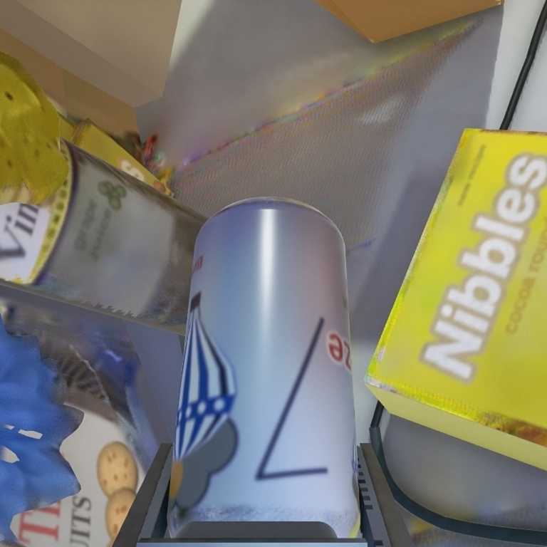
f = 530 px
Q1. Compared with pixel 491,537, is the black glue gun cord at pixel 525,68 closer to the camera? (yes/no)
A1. No.

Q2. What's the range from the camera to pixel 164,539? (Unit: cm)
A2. 6.4

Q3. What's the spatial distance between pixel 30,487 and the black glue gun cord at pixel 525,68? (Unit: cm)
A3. 31.8

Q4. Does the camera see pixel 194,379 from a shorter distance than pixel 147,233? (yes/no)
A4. Yes.

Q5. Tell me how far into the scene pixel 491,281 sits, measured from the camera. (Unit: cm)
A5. 20.2

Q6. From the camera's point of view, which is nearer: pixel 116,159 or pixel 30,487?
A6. pixel 30,487

